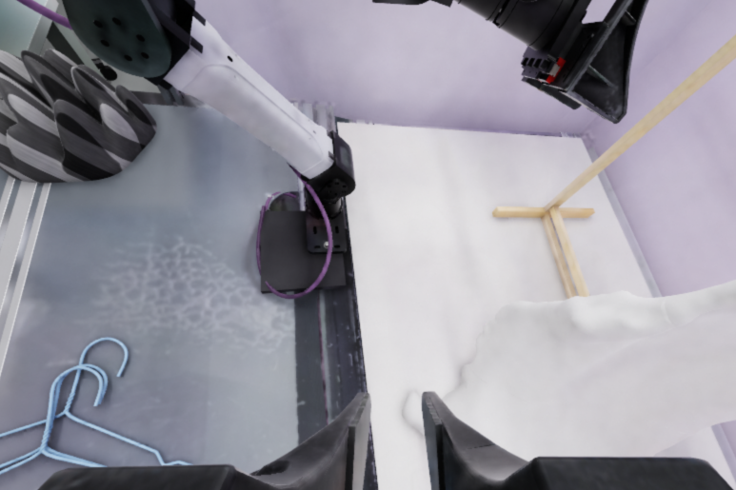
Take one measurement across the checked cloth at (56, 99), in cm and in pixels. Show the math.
Physical span ≈ 21.9 cm
Opposite edges: (55, 182), (57, 51)
Span in the image = √((57 − 55)² + (182 − 51)²) = 131 px
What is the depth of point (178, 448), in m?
0.416
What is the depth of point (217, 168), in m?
0.577
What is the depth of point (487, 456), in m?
0.072
